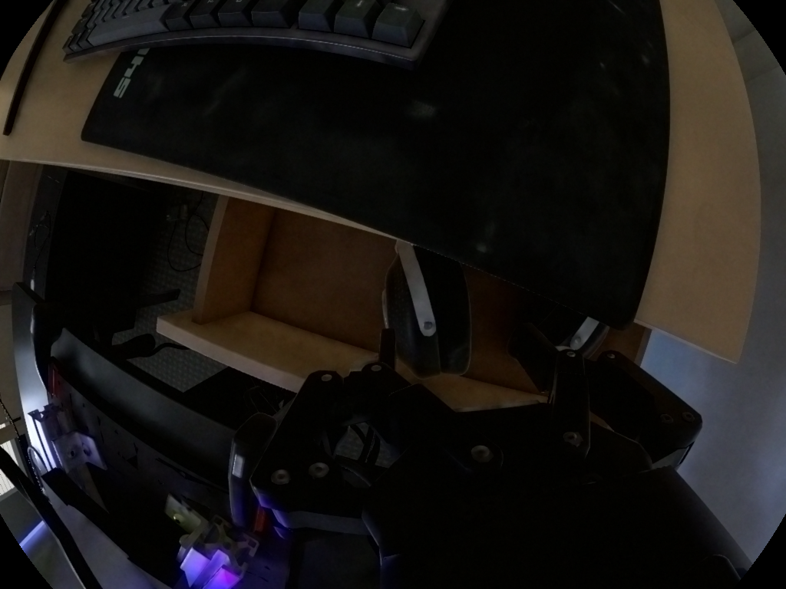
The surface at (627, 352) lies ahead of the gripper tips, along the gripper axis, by 1.5 in.
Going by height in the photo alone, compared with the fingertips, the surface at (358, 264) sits higher.
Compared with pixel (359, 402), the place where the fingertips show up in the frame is higher.
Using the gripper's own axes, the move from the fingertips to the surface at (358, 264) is 2.7 in to the left, 0.5 in up and 5.3 in forward.
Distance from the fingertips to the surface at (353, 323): 5.9 in.
